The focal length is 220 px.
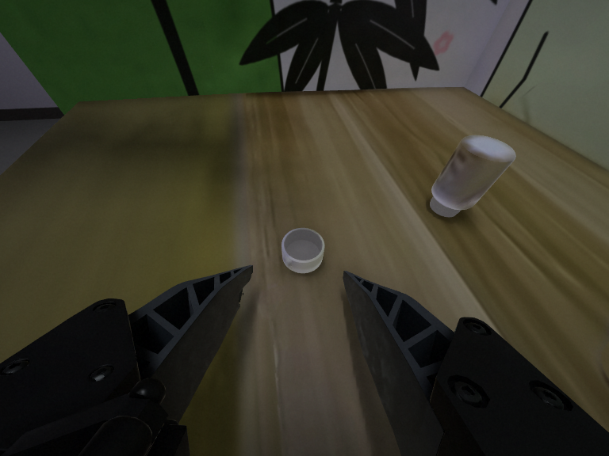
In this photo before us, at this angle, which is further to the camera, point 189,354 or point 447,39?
point 447,39

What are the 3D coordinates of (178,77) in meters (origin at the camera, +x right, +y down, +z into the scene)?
(-0.170, -0.205, 0.296)

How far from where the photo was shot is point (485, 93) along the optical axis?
1.150ft

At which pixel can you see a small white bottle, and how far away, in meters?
(473,171), 0.141 meters

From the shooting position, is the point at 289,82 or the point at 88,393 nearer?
the point at 88,393

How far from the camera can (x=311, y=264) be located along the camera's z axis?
133mm

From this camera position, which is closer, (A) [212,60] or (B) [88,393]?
(B) [88,393]

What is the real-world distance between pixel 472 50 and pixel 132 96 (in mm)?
509

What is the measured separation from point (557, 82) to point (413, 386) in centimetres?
41.1

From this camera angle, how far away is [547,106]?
276 millimetres

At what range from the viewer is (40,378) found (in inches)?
1.47

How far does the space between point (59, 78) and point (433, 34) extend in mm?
496

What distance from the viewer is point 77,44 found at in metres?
0.250

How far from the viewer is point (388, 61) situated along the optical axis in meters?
0.330

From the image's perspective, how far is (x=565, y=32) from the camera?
0.250 meters

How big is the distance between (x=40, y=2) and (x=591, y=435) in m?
0.447

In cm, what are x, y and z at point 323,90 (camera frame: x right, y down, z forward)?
(3.1, -22.0, 35.0)

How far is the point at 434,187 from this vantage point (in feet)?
0.561
